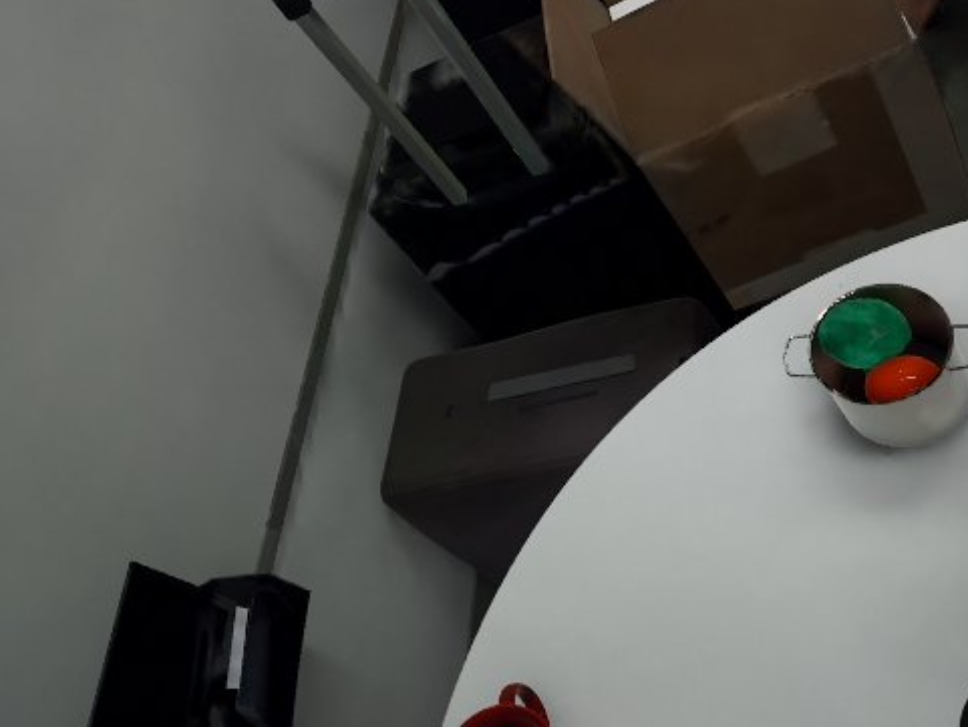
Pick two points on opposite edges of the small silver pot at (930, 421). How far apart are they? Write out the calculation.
Physical size ≈ 10.0 cm
Edge pixels: (849, 422), (925, 294)
Size in pixels = √((925 − 849)² + (422 − 294)²) = 149 px
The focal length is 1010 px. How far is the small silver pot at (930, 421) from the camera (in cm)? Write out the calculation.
Depth = focal length × physical size ÷ size in pixels = 1010 × 10.0 ÷ 149 = 67.8 cm
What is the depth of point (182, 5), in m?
1.316
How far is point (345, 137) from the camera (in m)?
1.563
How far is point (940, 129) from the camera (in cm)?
92.7
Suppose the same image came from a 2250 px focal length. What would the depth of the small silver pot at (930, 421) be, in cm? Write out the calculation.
Depth = focal length × physical size ÷ size in pixels = 2250 × 10.0 ÷ 149 = 151.0 cm
